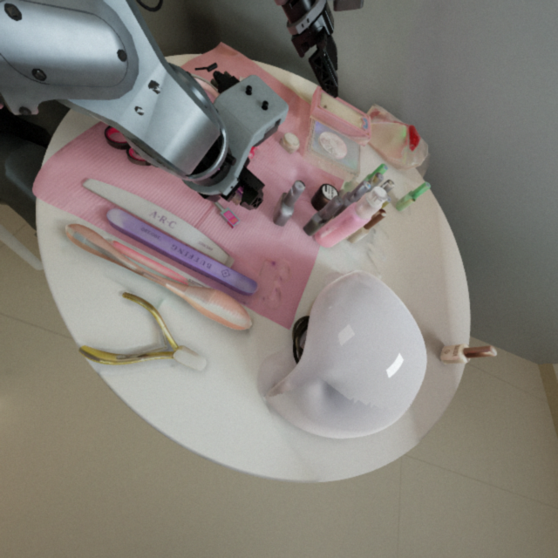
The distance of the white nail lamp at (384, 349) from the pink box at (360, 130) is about 16.8 inches.
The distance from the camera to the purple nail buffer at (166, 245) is 10.8 inches.
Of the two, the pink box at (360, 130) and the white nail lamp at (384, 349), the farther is the pink box.
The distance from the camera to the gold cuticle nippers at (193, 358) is 9.8 inches.
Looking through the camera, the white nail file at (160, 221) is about 11.5 inches away.
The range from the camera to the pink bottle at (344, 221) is 13.0 inches.
